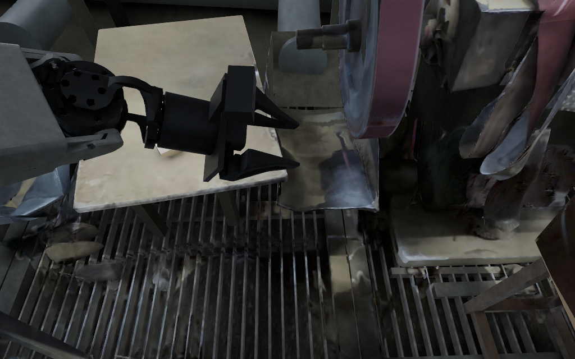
Query: depth of the stand at pixel 478,307
Give it in centimetres.
Result: 79.0
Query: depth check: the hanging belt at pixel 492,114 vs the long twisted strip at pixel 554,30, which is farther
Result: hanging belt
Query: In terms of distance from the camera, does the surface at 559,18 exceed the surface at 32,15?
Result: No
Query: Estimate the camera's range to the large blue-grey disc at pixel 371,74. Give it in centimetres.
Result: 44.6
Query: which is nearer, the surface at 63,140 or the surface at 167,18
Result: surface at 63,140
Query: Depth comparison between the surface at 260,43 and the surface at 268,125: which is farther?
Result: surface at 260,43
